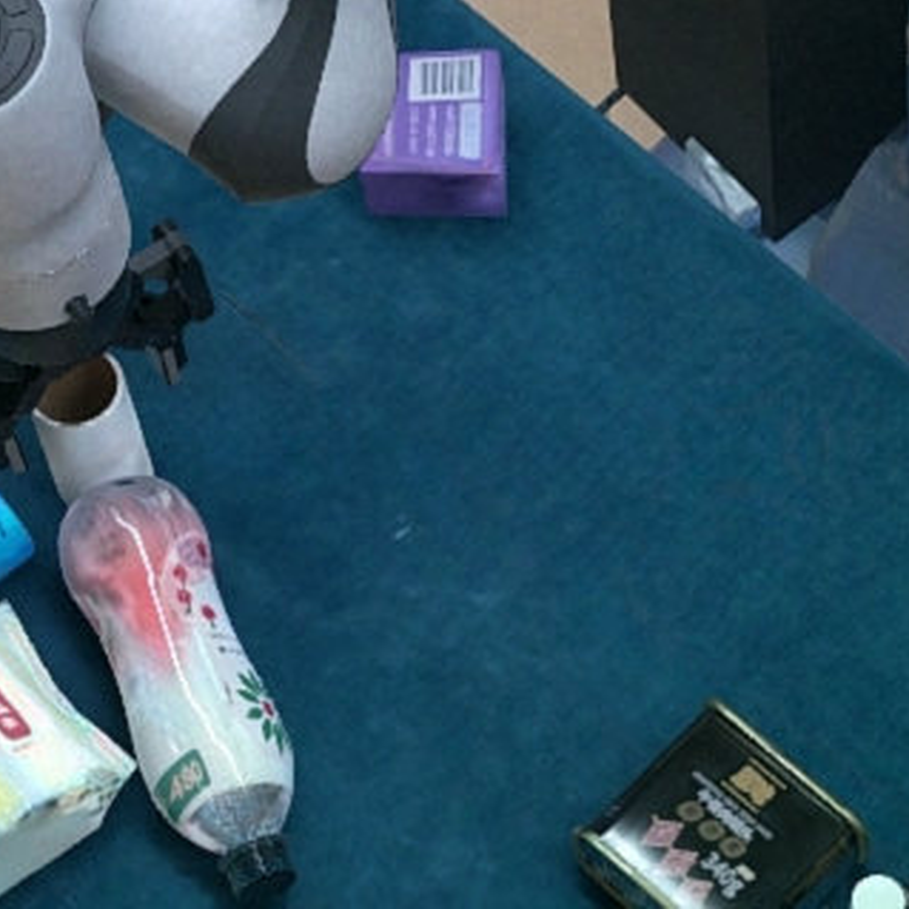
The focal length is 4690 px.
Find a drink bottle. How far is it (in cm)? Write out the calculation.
Position in the image: (146, 608)
Edge pixels: (106, 482), (249, 843)
Size in pixels = sqrt((249 - 106)^2 + (843 - 482)^2) = 388 px
Physical size ≈ 18.7 cm
Depth = focal length * physical size / size in pixels = 4690 * 18.7 / 388 = 226.0 cm
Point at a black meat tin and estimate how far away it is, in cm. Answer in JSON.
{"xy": [722, 827], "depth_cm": 208.6}
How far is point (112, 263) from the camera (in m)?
2.022
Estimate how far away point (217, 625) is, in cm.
215.7
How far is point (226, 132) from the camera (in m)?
1.921
